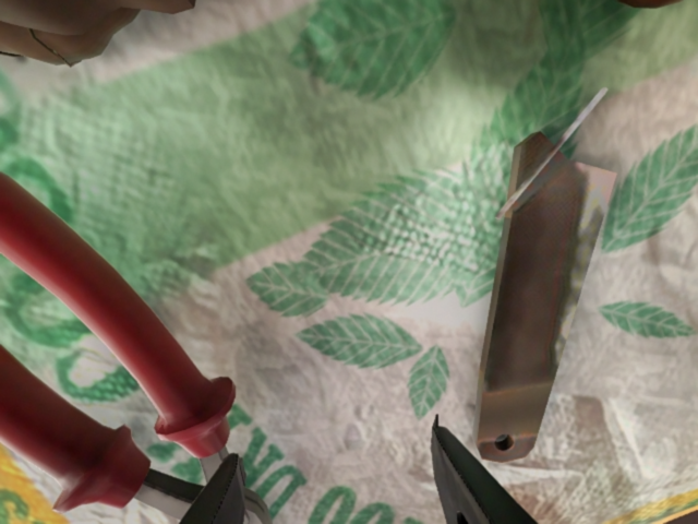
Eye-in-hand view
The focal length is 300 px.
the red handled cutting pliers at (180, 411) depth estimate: 106 mm.
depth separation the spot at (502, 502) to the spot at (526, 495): 86 mm.
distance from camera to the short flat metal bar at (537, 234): 114 mm.
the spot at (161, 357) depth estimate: 102 mm.
